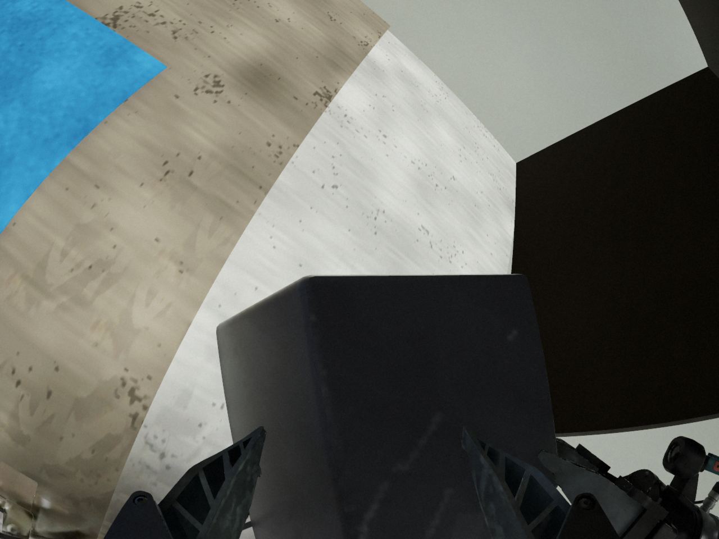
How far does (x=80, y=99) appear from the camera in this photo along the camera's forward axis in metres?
0.201

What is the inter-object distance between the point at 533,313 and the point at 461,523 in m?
0.154

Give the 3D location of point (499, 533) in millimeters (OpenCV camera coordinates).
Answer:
(45, 85, 92)

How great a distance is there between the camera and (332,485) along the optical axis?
0.415 feet

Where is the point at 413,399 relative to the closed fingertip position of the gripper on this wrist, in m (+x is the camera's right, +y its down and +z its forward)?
(0.022, -0.015, 0.013)

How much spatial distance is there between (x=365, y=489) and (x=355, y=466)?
0.011m

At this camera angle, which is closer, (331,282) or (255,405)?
(331,282)

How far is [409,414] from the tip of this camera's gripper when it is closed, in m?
0.024

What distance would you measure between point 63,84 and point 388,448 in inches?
12.75

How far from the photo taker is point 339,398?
0.136 m

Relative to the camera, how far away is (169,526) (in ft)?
0.273

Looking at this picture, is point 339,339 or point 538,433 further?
point 538,433

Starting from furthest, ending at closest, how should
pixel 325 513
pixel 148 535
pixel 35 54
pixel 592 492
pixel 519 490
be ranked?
pixel 35 54
pixel 592 492
pixel 325 513
pixel 519 490
pixel 148 535

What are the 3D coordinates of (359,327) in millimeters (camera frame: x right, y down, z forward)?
(0, 24, 151)

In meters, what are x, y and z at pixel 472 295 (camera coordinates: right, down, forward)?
(0.065, 0.015, 0.206)

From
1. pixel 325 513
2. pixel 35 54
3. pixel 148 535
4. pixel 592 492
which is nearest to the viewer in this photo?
pixel 148 535

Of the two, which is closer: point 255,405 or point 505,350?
point 255,405

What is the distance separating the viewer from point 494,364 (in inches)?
7.93

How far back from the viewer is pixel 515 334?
8.82 inches

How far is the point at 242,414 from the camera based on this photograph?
0.200 meters

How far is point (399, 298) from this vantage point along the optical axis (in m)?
0.169

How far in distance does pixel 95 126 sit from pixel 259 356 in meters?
0.206

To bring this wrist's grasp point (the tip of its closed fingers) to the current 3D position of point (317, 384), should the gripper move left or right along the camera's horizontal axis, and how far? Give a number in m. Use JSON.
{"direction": "left", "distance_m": 0.018}

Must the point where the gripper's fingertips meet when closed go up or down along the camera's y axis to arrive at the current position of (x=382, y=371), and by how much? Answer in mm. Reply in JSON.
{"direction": "up", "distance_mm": 30}

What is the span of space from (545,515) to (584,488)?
0.380 feet

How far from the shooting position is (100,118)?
8.27 inches

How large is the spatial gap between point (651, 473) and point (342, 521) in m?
0.228
